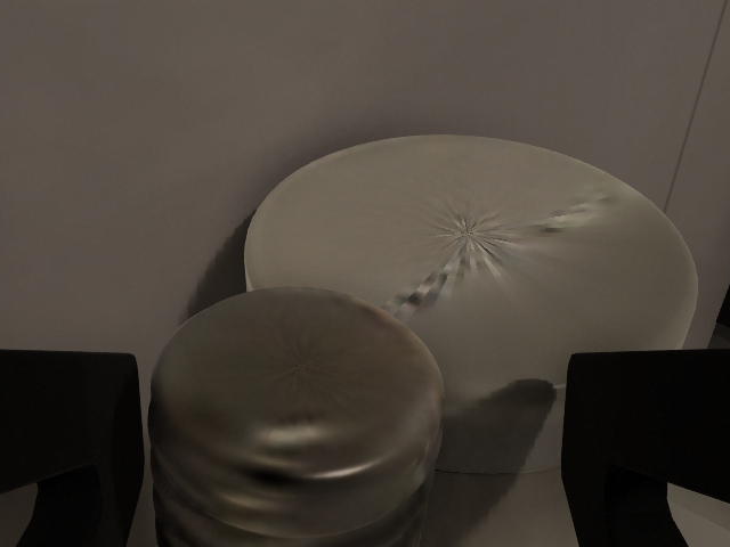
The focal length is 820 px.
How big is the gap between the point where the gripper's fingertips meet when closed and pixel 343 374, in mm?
20

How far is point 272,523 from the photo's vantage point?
0.062 meters

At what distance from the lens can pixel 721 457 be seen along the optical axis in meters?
0.053

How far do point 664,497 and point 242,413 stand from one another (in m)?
0.039

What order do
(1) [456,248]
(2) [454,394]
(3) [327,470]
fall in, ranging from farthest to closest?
(1) [456,248]
(2) [454,394]
(3) [327,470]

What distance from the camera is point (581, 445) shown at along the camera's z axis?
82mm

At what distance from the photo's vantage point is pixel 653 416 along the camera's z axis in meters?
0.063

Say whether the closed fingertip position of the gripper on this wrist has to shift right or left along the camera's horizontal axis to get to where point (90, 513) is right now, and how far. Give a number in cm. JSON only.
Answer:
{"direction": "left", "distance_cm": 2.3}

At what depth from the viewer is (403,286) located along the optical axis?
106 mm

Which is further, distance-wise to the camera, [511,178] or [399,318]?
[511,178]

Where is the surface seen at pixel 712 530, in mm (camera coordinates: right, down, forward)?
(92, 68, 218)

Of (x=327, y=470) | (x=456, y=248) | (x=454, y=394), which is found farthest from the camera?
(x=456, y=248)

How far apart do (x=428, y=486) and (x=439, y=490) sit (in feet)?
0.102

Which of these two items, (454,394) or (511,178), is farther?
(511,178)

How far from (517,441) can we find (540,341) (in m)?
0.012

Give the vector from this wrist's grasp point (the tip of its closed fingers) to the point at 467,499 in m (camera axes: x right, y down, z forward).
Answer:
(0.014, 0.013, 0.014)

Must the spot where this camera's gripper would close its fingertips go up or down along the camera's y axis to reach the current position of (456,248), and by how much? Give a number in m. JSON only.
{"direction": "up", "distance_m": 0.019}

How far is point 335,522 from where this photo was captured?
0.063 m

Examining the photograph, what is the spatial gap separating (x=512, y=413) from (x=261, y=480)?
4.1 centimetres

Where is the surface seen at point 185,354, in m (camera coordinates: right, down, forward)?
(-0.015, 0.007, 0.070)

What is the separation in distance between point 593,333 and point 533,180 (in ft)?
0.120

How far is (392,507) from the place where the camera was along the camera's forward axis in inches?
2.57

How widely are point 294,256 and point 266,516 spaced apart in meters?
0.053

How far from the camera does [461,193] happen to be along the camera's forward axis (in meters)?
0.125

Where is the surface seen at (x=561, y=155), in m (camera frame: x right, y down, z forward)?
(0.033, -0.020, 0.136)

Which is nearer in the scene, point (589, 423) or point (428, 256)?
point (589, 423)

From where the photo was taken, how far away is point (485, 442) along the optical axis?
0.315ft
